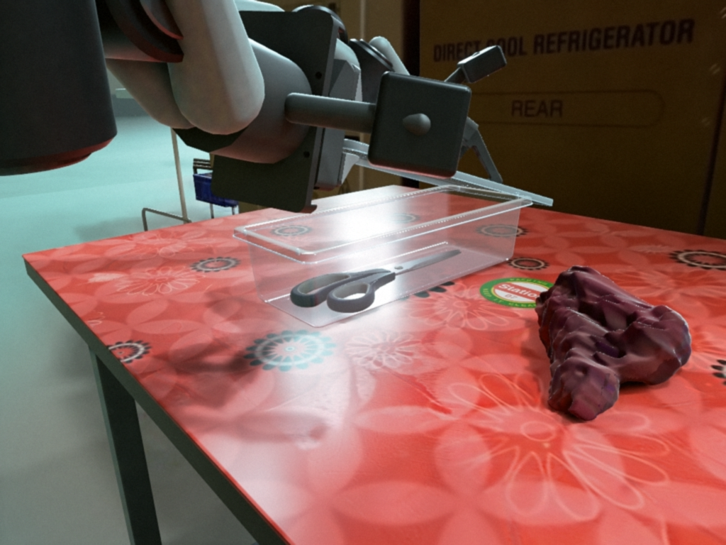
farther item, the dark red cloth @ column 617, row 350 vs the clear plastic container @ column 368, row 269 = clear plastic container
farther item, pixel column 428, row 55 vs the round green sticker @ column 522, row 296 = pixel column 428, row 55
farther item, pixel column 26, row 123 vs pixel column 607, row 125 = pixel column 607, row 125
